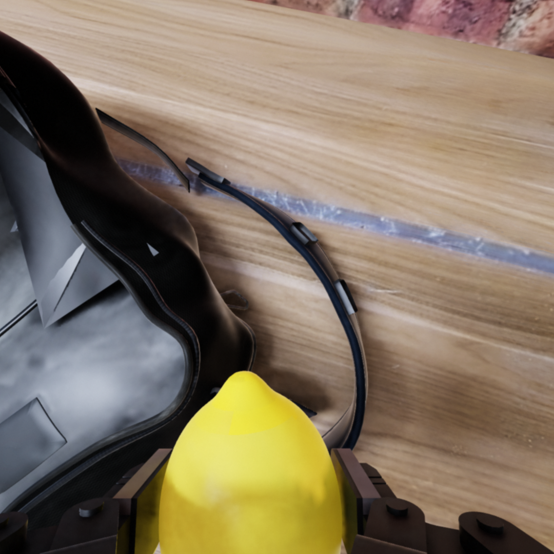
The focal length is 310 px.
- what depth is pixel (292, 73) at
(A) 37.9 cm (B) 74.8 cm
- (A) 37.9 cm
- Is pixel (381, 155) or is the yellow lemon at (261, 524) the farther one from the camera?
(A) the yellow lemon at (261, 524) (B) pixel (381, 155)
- (B) pixel (381, 155)
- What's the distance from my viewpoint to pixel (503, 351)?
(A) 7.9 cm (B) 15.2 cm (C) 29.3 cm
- (C) 29.3 cm
